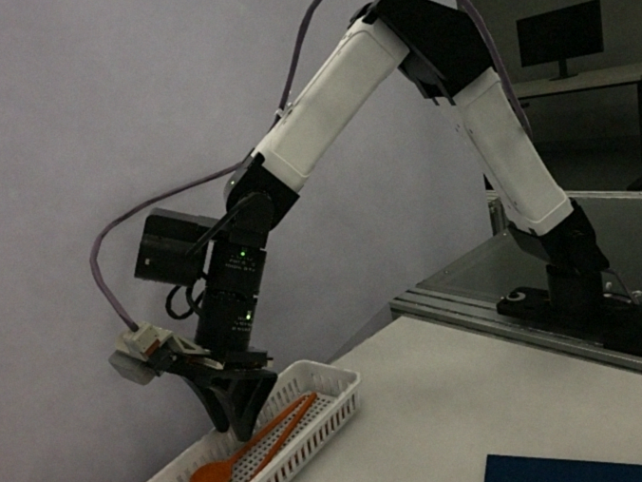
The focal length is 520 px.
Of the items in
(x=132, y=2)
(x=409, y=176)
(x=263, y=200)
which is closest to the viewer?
(x=263, y=200)

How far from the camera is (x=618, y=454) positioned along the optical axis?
467mm

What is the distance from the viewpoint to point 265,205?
496 millimetres

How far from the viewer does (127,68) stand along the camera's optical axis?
0.586m

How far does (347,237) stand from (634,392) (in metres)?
0.425

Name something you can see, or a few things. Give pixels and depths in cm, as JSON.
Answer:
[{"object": "orange chopstick", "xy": [302, 411], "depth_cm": 62.0}]

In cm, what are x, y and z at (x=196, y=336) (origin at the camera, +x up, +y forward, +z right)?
(-9.7, 53.2, -12.7)

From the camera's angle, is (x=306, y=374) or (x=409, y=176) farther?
(x=409, y=176)

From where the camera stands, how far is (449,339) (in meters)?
0.719

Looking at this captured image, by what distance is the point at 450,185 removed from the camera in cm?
95.4

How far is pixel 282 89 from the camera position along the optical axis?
71.4 centimetres

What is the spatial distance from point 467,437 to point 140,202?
442mm

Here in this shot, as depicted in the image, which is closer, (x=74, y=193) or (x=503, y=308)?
(x=74, y=193)

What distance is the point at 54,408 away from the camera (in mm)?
568

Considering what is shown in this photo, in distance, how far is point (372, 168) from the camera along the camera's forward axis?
0.830 metres

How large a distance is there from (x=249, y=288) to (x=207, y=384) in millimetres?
102

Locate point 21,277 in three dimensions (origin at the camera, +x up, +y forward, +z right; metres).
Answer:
(-0.037, 0.538, -0.307)

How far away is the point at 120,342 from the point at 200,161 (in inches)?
10.21
